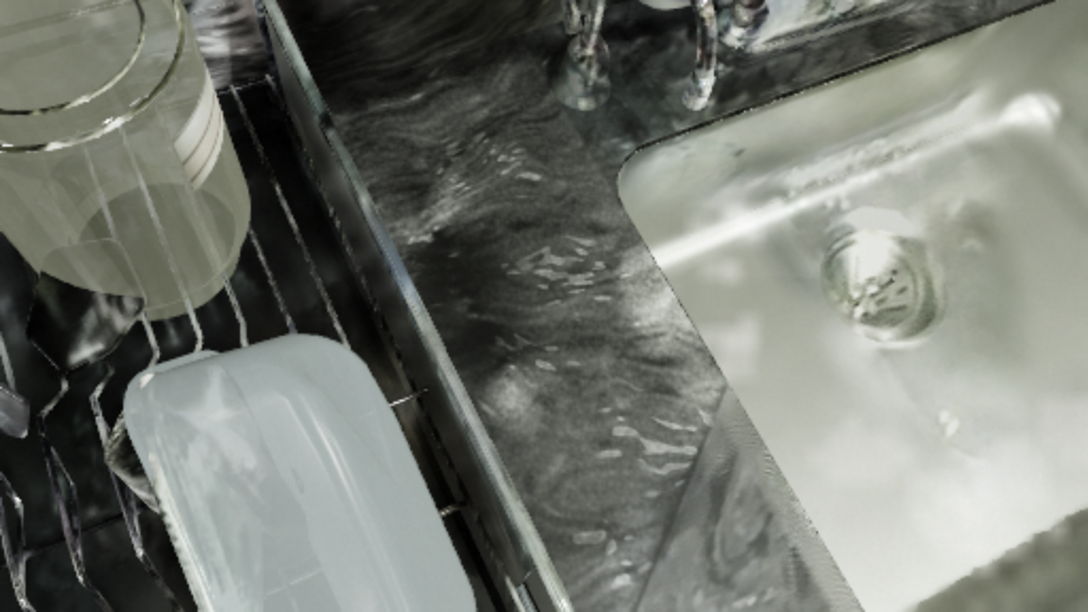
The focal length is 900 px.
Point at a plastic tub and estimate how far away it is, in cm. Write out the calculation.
Location: (330, 502)
Opposite edges: (187, 545), (408, 446)
Size in the image = √((408 - 187)² + (545 - 446)²) = 242 px
Real size ≈ 8.8 cm
Depth = focal length × real size / size in the image = 900 × 8.8 / 242 = 32.7 cm
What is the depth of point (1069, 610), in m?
0.584
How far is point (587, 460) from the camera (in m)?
0.531
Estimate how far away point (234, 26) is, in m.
0.540
